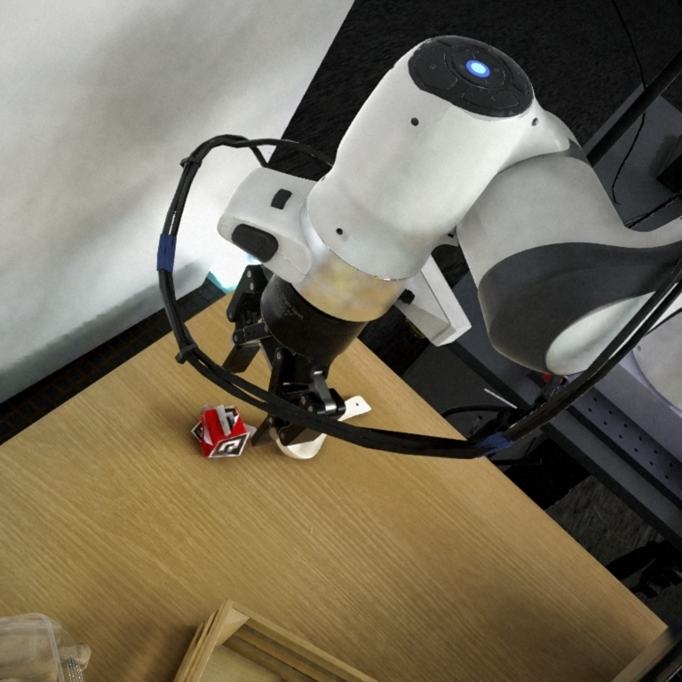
> Estimate how far the spot at pixel (594, 267) lies from the spot at pixel (323, 38) in the physical scene. (in mm) Use a full sentence.
The segment joining the spot at pixel (323, 38) and the spot at pixel (594, 267) has a length of 394 mm.
> Estimate how far the spot at pixel (671, 329) lies from the spot at pixel (108, 570) in the physical scene. (in mm) Use a full sentence.
The segment joining the spot at pixel (108, 570) and the spot at pixel (671, 329) has a length of 752 mm.
> Estimate how far the spot at pixel (223, 205) lies from the spot at pixel (567, 470) in the physical scene. (in mm) Use a full sentence.
The segment joining the spot at pixel (567, 470) and the spot at pixel (223, 205) has a length of 703 mm.
> The spot at pixel (108, 570) is how far from the camera? (in mm) Use a full sentence.
Looking through the camera, the spot at pixel (108, 570) is about 611 mm away.
> whats closer to the camera the spot at pixel (531, 470) or the spot at pixel (223, 205)
Use a full sentence.
Looking at the spot at pixel (531, 470) and the spot at pixel (223, 205), the camera sits closer to the spot at pixel (223, 205).
> Depth estimate for the spot at pixel (567, 470), please. (in mm) Use a full sentence.
Relative to the camera, the spot at pixel (567, 470) sits at a depth of 1258 mm.
> What's the distance from my viewpoint to the spot at pixel (671, 329)? (in mm) Use a full sentence.
As far as I can tell, the spot at pixel (671, 329) is 1043 mm from the camera.
